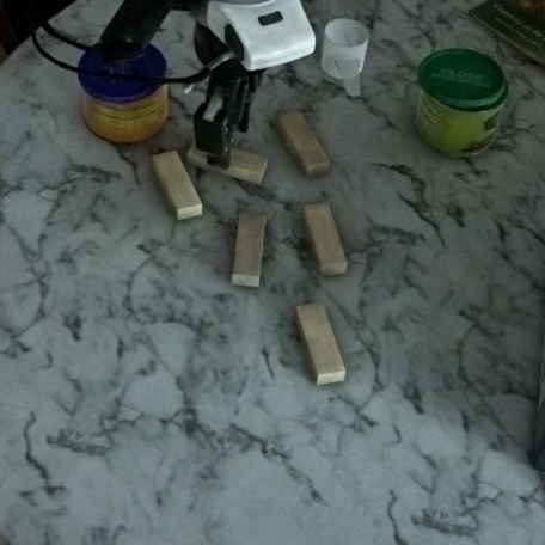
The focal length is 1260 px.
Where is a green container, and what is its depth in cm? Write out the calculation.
Pixel: (452, 71)
Edge pixels: (418, 70), (504, 84)
Apparent size = sqrt((504 - 418)**2 + (84 - 70)**2) = 87 px
Actual size ~ 8.5 cm
Distance from the camera = focal length * actual size / apparent size = 1260 * 8.5 / 87 = 123.1 cm
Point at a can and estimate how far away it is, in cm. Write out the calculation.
Pixel: (438, 128)
Edge pixels: (413, 125), (500, 117)
Apparent size = sqrt((500 - 413)**2 + (125 - 117)**2) = 87 px
Actual size ~ 9.0 cm
Distance from the camera = focal length * actual size / apparent size = 1260 * 9.0 / 87 = 130.3 cm
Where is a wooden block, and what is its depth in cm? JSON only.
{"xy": [308, 323], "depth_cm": 109.6}
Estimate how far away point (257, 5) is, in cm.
104.0
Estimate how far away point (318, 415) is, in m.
1.05
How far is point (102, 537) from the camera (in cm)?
96.3
